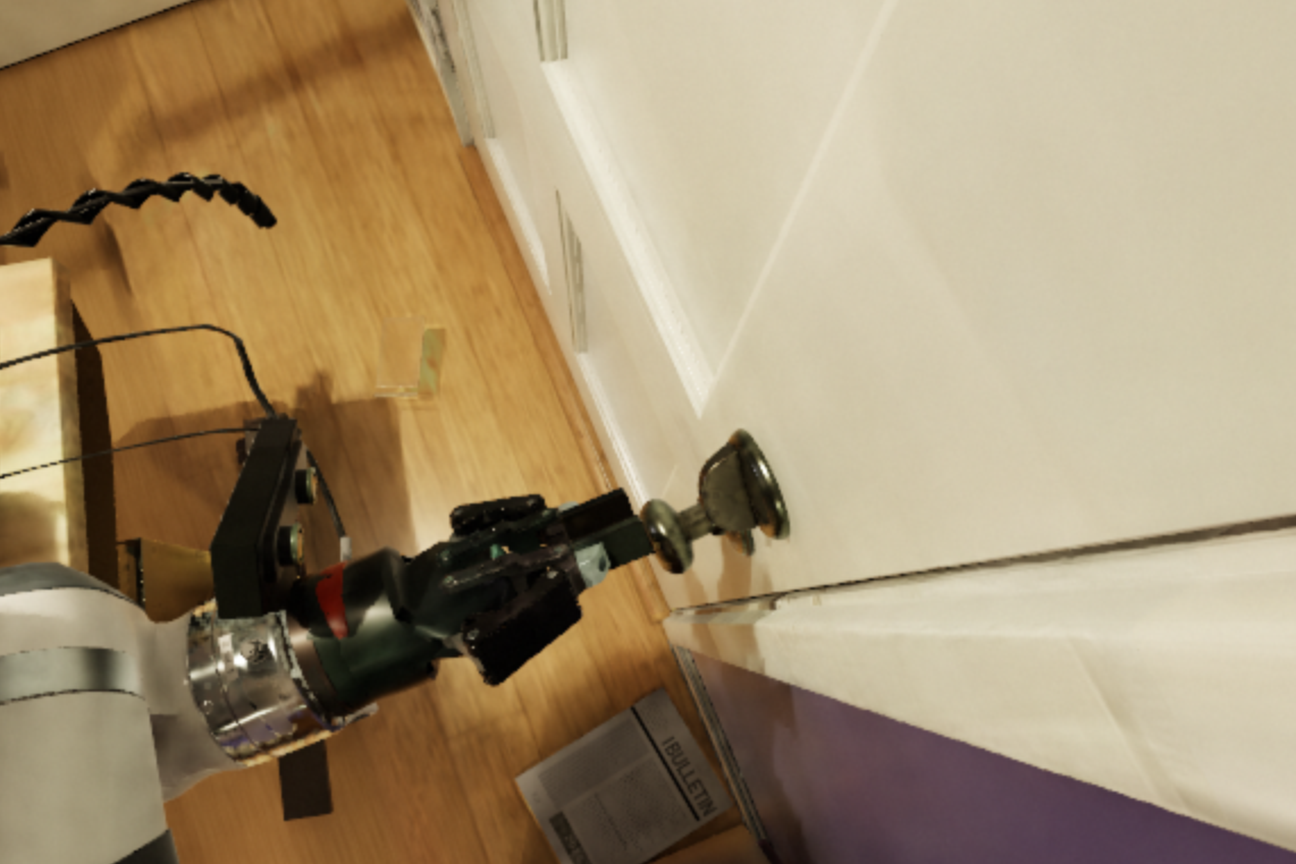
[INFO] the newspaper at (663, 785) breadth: 28 cm.
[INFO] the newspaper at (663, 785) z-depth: 139 cm.
